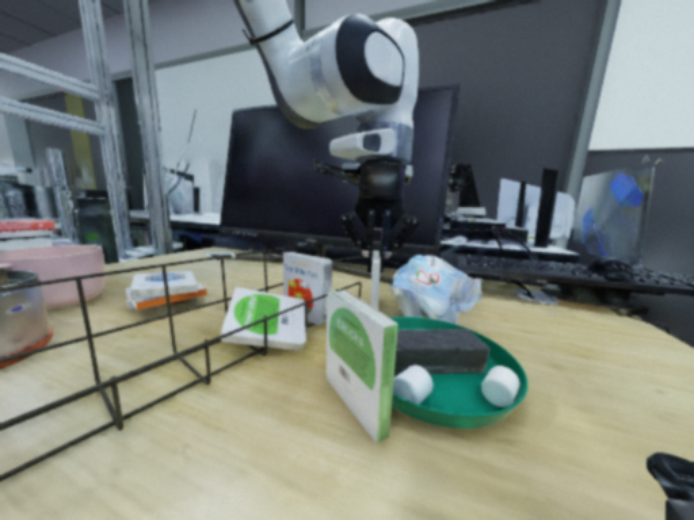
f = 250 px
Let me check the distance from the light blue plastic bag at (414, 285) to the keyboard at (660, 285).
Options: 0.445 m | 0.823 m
0.445 m

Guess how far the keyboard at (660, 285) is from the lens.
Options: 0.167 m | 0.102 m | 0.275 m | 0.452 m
0.452 m

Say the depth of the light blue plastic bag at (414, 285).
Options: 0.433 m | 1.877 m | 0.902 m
0.433 m

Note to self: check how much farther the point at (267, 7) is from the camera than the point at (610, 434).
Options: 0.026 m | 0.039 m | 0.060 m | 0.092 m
0.092 m

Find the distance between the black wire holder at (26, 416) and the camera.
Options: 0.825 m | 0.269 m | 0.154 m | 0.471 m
0.154 m

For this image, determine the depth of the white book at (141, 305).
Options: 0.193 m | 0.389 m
0.389 m

